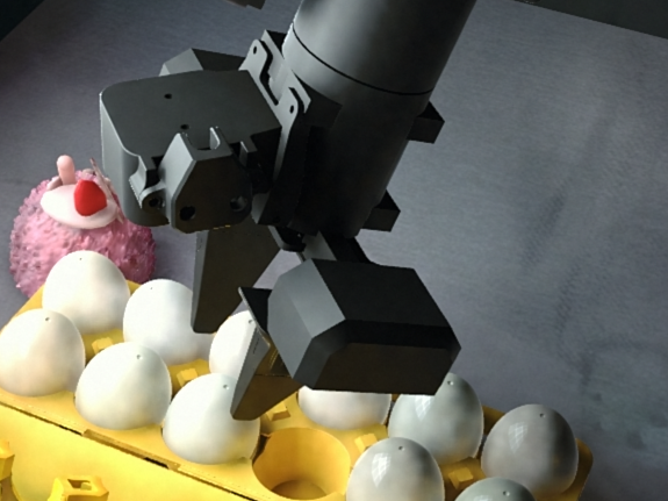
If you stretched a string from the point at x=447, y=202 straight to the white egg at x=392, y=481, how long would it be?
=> About 10.2 inches.
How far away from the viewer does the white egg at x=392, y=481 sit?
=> I'd estimate 24.2 inches.
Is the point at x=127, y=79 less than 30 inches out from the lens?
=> No.
